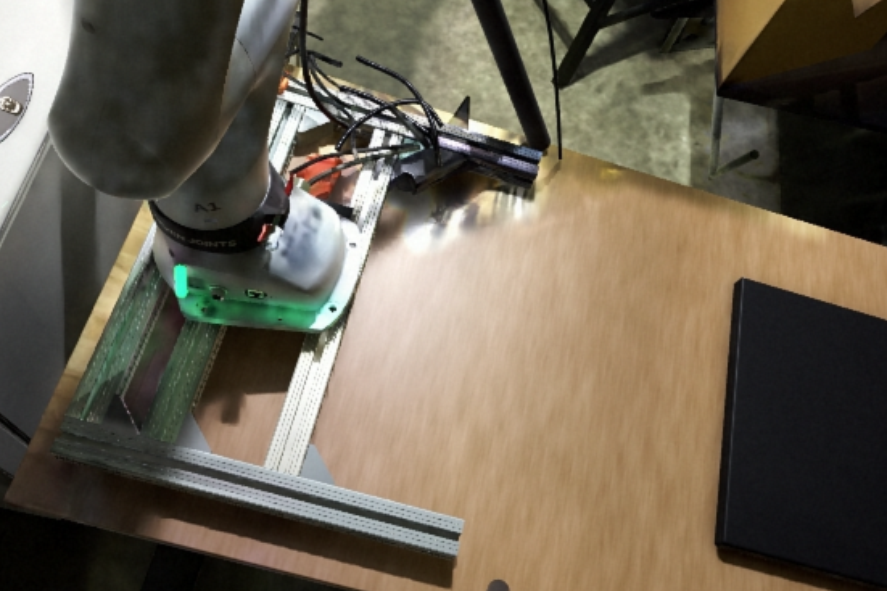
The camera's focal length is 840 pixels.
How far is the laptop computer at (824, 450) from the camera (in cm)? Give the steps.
Actual size: about 33.9 cm
Edge pixels: (815, 572), (836, 304)
Size in the image = sqrt((836 - 815)^2 + (572 - 304)^2) = 269 px
Distance from the camera = focal length * actual size / size in the image = 840 * 33.9 / 269 = 105.9 cm
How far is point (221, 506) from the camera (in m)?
0.863
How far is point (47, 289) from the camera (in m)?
1.066
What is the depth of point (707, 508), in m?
0.967
